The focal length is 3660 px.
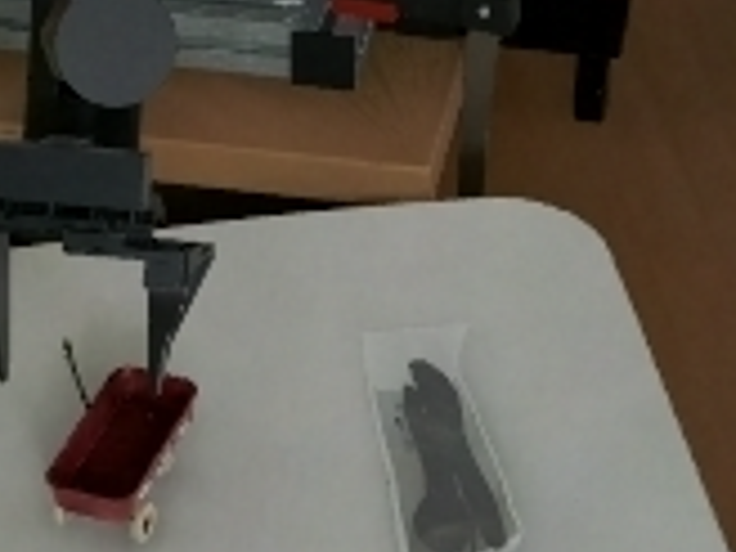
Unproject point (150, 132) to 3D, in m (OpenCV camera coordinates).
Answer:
(-0.126, -0.083, 2.122)

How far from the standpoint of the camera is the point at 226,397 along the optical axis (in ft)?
6.436

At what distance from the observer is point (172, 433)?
1.877 metres

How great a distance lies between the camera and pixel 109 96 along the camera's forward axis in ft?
5.492

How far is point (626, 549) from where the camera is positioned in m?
1.863

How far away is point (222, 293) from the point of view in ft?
6.659

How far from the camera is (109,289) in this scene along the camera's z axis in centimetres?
203.5

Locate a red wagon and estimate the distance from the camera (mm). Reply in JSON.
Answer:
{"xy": [100, 446], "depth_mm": 1897}

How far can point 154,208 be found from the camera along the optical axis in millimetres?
1775

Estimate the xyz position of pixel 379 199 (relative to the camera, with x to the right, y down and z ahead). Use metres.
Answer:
(0.006, -0.044, 2.114)

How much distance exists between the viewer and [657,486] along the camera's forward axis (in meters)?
1.900
